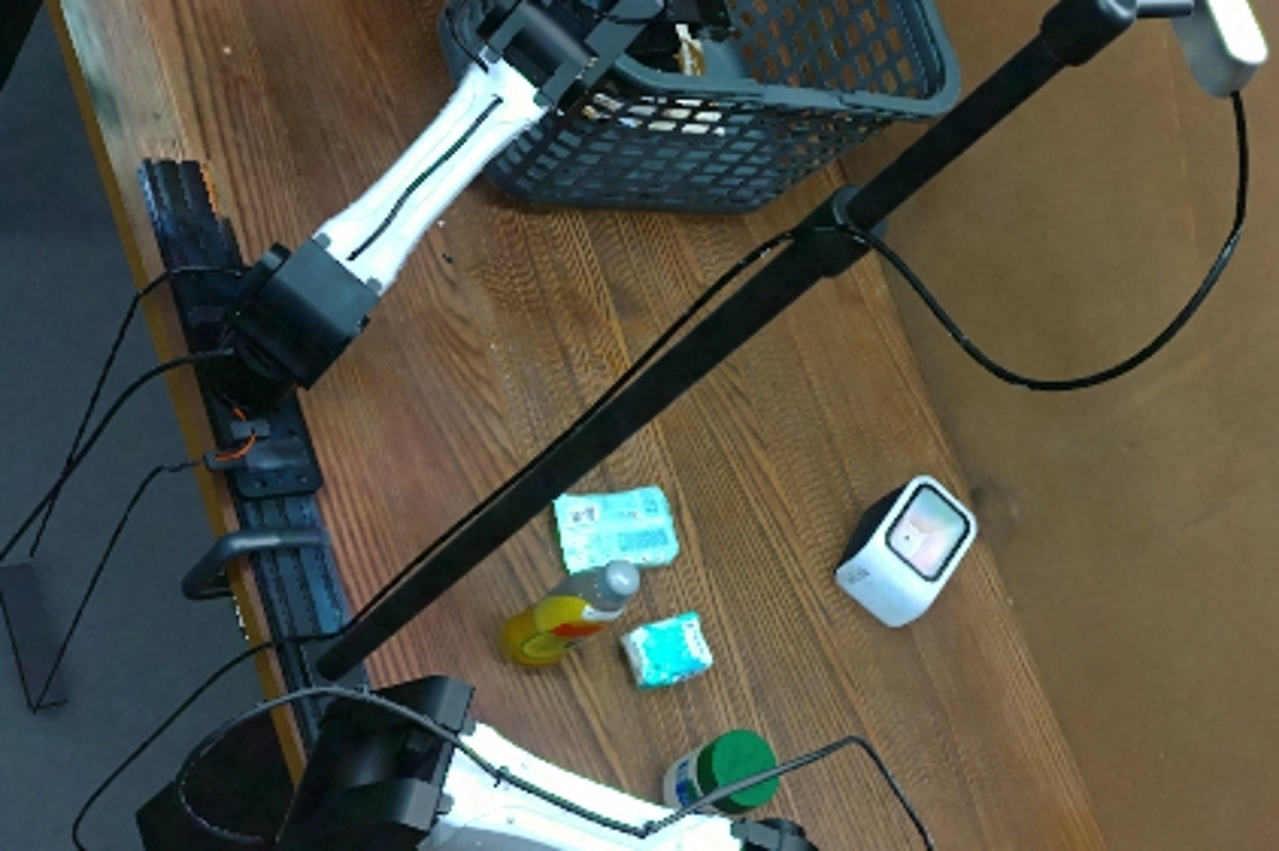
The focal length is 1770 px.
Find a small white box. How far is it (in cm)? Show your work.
Location: (922, 534)
Edge pixels: (860, 604), (948, 494)
Apparent size = sqrt((948 - 860)^2 + (604 - 494)^2) = 141 px
True size: about 13.9 cm
Distance = focal length * true size / apparent size = 1770 * 13.9 / 141 = 174.5 cm
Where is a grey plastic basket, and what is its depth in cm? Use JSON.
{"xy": [734, 165], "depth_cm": 168.2}
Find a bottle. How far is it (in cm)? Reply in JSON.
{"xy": [528, 643], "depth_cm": 144.0}
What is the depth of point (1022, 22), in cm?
176.2
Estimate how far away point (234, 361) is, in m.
1.338
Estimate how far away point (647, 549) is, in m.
1.589
